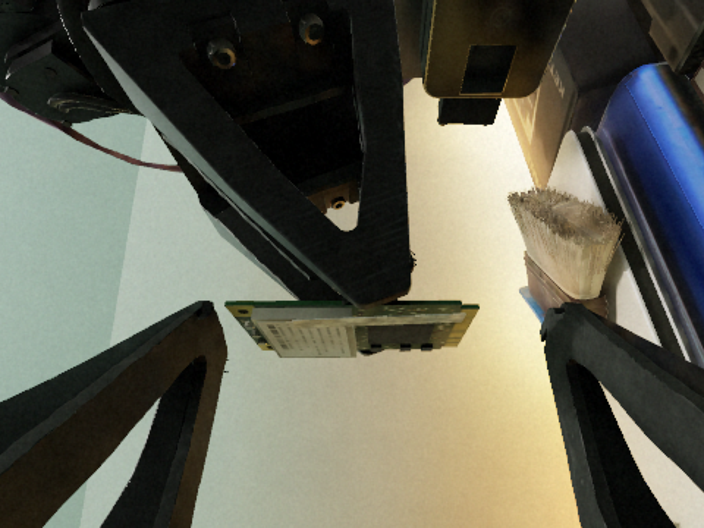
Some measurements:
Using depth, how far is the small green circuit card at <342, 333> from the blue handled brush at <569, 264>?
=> 14.1 cm
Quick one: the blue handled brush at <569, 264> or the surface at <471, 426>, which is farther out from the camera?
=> the surface at <471, 426>
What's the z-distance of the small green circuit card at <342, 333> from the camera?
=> 8.7 cm
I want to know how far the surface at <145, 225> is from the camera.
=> 54.6 cm
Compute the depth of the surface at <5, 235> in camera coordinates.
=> 60.5 cm
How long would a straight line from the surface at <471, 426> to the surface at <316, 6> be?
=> 34.9 cm
